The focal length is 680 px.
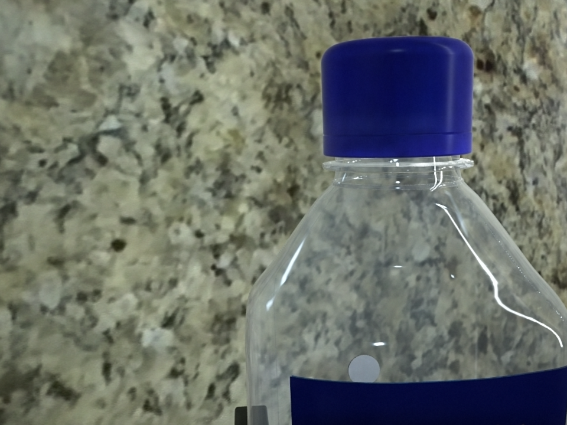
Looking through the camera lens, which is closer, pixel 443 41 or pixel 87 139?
pixel 443 41

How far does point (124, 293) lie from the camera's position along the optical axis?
0.27 meters

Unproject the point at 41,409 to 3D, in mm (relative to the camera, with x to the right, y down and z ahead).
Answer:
(-92, 75, 261)

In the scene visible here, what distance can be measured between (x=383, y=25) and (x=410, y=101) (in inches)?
7.73

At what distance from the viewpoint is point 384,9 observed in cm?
30.8

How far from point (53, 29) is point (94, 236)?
3.21 inches

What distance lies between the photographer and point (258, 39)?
290 millimetres

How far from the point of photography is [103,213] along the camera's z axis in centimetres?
26.9

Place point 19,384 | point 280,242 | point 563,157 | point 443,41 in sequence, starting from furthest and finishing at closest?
point 563,157 → point 280,242 → point 19,384 → point 443,41

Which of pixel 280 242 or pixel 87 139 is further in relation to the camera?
pixel 280 242

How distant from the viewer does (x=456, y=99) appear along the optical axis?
0.13 meters

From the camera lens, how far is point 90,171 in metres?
0.27

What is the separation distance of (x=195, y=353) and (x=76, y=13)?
14.3 cm

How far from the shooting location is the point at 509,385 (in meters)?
0.11

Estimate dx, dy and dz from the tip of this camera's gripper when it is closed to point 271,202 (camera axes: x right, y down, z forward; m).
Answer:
(-0.029, -0.058, 0.126)

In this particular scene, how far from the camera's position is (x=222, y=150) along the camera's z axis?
11.19 inches

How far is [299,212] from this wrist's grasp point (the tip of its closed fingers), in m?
0.14

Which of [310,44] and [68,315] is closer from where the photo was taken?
[68,315]

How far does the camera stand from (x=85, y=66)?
26.9 cm

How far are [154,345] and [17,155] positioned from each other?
0.298ft

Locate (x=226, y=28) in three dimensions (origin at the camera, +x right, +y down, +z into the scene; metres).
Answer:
(-0.024, -0.077, 0.286)

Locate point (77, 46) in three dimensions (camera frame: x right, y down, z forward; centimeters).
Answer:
(-8.1, -6.5, 26.8)

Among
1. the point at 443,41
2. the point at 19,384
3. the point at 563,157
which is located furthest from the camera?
the point at 563,157

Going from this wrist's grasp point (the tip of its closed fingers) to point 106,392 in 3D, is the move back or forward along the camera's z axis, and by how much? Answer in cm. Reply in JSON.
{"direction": "forward", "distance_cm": 10.4}

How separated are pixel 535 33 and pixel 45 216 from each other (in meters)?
0.24

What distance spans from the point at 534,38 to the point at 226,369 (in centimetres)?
21.5

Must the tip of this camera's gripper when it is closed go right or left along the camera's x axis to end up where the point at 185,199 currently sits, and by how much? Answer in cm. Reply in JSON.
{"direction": "left", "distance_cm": 6.4}
